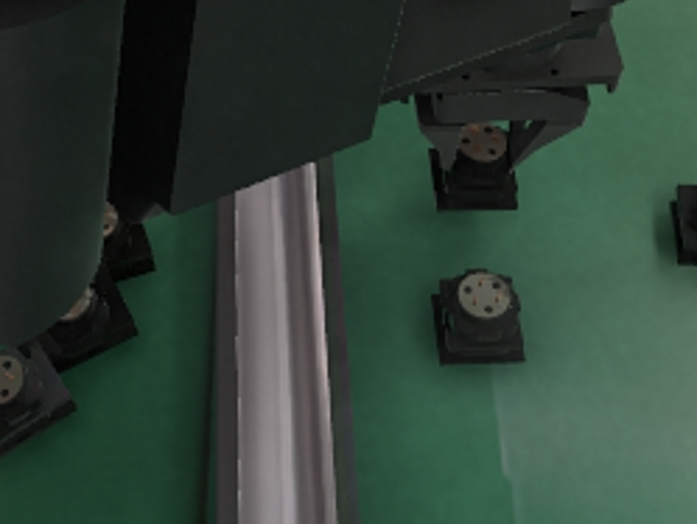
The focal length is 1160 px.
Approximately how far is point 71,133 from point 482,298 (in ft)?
1.252

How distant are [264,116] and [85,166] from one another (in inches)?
2.28

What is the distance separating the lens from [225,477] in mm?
540

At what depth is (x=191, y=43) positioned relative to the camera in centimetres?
26.0

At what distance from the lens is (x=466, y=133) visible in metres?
0.622

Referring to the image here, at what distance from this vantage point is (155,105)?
0.278 meters

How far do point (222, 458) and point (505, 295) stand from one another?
0.165 meters

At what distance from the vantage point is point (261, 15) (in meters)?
0.271

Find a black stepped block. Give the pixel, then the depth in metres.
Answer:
[460,320], 0.600 metres

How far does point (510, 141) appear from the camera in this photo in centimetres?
62.3

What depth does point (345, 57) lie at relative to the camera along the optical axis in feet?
1.003

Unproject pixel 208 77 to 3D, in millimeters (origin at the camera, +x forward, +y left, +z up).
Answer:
(271, 33, 44)

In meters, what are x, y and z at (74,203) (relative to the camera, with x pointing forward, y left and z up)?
(0.256, 0.062, 0.013)

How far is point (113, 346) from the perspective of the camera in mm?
614
